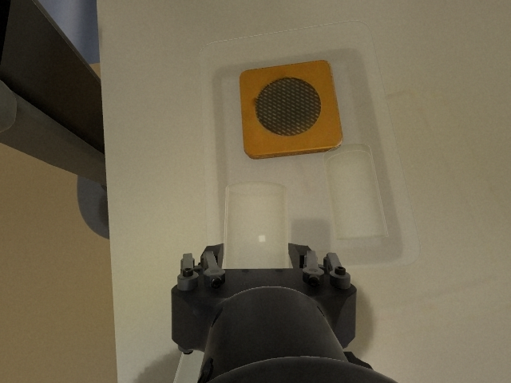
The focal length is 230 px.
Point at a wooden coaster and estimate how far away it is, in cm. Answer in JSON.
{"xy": [289, 118], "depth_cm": 34.6}
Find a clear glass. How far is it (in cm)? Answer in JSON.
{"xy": [350, 217], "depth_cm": 27.0}
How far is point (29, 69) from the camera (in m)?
0.33
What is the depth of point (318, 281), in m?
0.11
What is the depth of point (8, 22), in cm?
30.4
